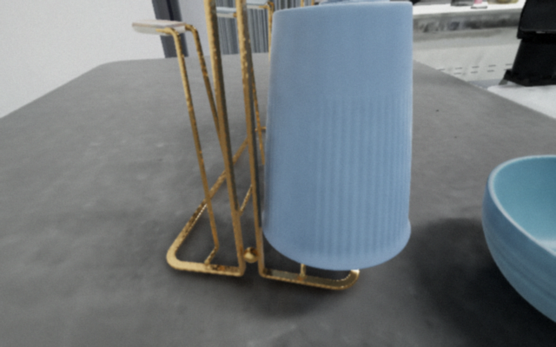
Question: The blue cup seen at (320, 155) nearer to the lens than the gold wire cup rack seen at (250, 254)?
Answer: yes

Question: Point (445, 262) nearer to the lens than point (340, 254)?
Answer: no

Question: Point (237, 280) nearer to the lens than point (366, 33)?
Answer: no

